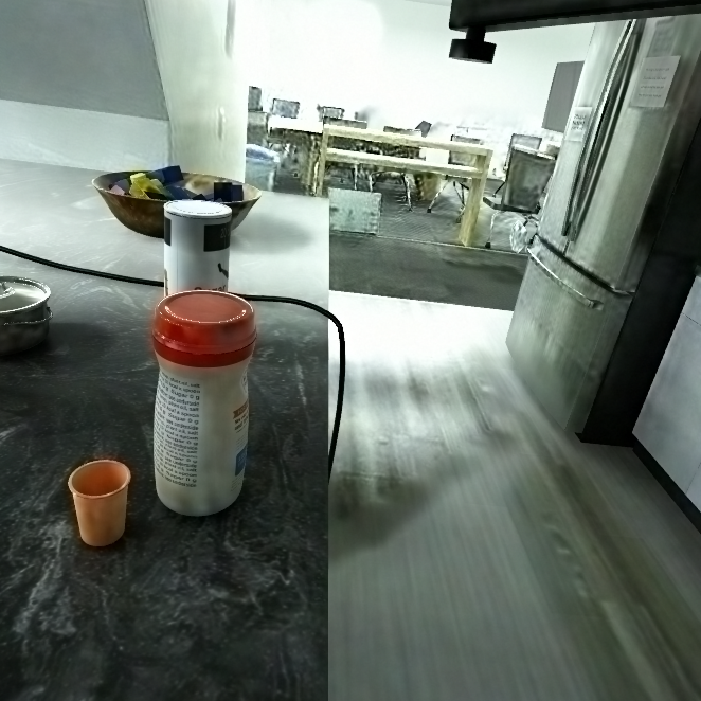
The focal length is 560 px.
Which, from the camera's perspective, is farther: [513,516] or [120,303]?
[513,516]

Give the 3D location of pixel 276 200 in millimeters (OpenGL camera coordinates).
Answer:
(-213, 433, -1591)

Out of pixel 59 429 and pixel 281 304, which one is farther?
pixel 281 304

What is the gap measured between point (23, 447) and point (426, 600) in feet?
4.54

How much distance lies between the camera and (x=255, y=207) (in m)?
1.48

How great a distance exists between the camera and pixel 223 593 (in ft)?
1.29

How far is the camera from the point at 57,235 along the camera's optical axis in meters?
1.04

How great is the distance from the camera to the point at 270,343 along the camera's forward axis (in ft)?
2.48

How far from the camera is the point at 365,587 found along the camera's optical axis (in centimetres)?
163.3

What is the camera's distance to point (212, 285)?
0.66m

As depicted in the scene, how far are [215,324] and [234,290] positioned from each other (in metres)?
0.55

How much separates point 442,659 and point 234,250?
115.5cm

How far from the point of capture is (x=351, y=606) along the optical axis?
156.7cm

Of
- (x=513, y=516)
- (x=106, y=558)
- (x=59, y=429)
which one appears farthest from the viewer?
(x=513, y=516)

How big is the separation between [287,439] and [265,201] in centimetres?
113.1

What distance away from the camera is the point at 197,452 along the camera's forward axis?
0.42 m

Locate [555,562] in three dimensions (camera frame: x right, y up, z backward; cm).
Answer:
(65.4, -67.8, -183.1)
